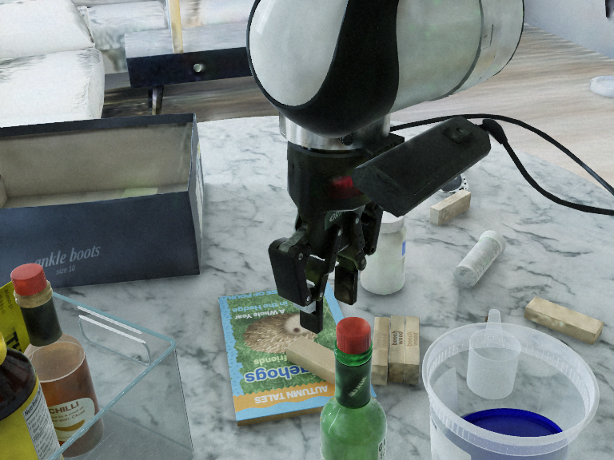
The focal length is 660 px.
**Question:** Estimate the distance from the camera to the wooden block at (589, 329). Use a full sentence.
**Answer:** The distance from the camera to the wooden block at (589, 329) is 26.7 inches.

**Question:** Estimate the distance from the camera to the green bottle at (342, 415). Use a full sentence.
**Answer:** The distance from the camera to the green bottle at (342, 415) is 18.1 inches.

**Question:** Estimate the distance from the camera to the block at (320, 361). Use a full sentence.
**Answer:** The distance from the camera to the block at (320, 361) is 25.0 inches.

**Question:** Give your best guess for how wide the wooden block at (589, 329) is. Use a full sentence.
**Answer:** The true width of the wooden block at (589, 329) is 1.2 inches.

**Question:** I need the actual distance from the green bottle at (342, 415) to the block at (320, 361), not the on-screen one. Use a full sentence.
**Answer:** distance from the green bottle at (342, 415) to the block at (320, 361) is roughly 6.9 inches

